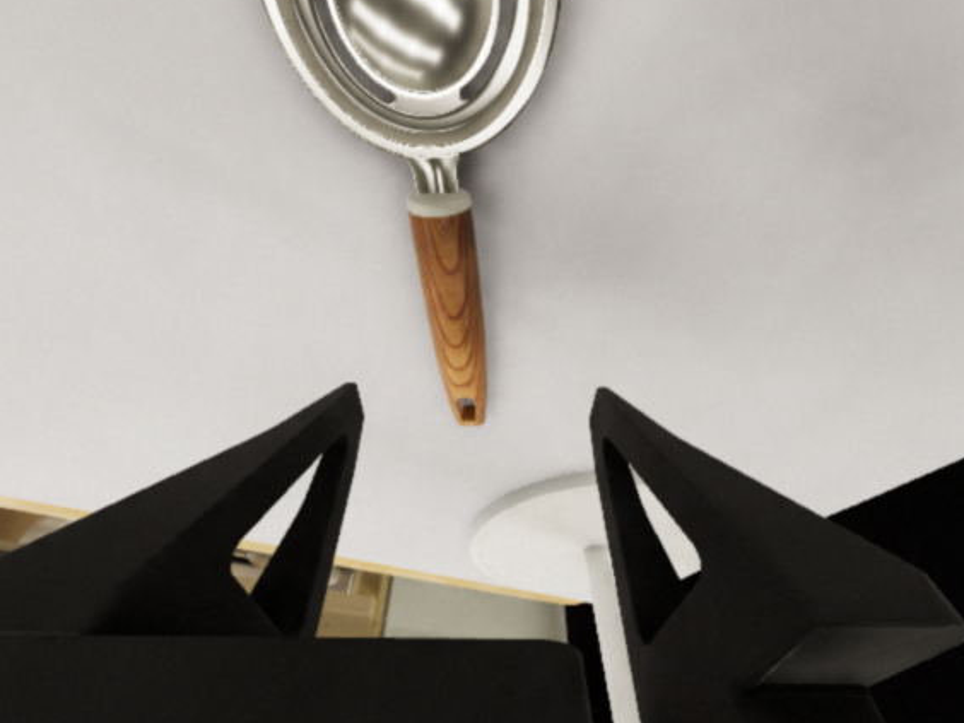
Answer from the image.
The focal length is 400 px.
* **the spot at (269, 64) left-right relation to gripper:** left
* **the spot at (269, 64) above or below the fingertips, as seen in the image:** above
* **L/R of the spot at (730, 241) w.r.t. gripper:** right
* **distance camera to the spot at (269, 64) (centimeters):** 11.7
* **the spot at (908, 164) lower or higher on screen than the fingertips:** higher
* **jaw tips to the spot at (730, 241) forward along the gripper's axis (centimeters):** 6.6
